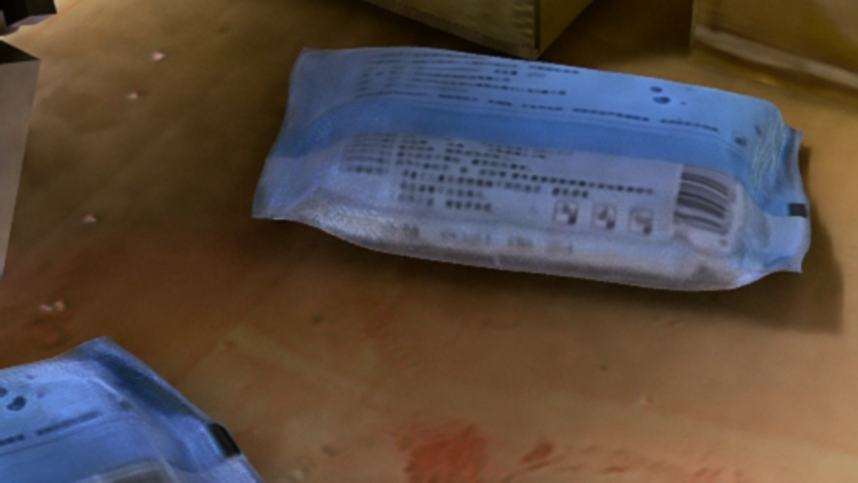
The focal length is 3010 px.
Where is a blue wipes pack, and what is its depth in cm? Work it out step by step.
Position in the image: (639, 207)
Edges: (278, 134), (808, 203)
Size in the image = sqrt((808 - 278)^2 + (203 - 134)^2) = 534 px
True size ≈ 12.3 cm
Distance from the camera = focal length * true size / size in the image = 3010 * 12.3 / 534 = 69.3 cm
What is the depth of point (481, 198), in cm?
66.8
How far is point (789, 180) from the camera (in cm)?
70.9
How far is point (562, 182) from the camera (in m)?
0.67
